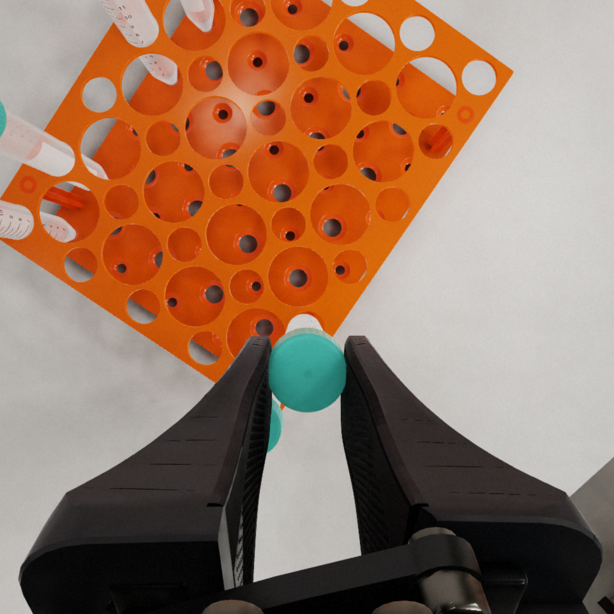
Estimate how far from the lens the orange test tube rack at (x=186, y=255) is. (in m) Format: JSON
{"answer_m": 0.257}

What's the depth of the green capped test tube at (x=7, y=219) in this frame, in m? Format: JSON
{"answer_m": 0.190}

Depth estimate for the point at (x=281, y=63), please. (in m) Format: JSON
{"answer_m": 0.252}

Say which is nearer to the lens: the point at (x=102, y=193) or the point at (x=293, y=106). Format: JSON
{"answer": "point at (x=102, y=193)"}

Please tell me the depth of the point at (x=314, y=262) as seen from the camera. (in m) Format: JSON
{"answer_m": 0.259}

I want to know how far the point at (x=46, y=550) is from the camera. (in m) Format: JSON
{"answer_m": 0.048}

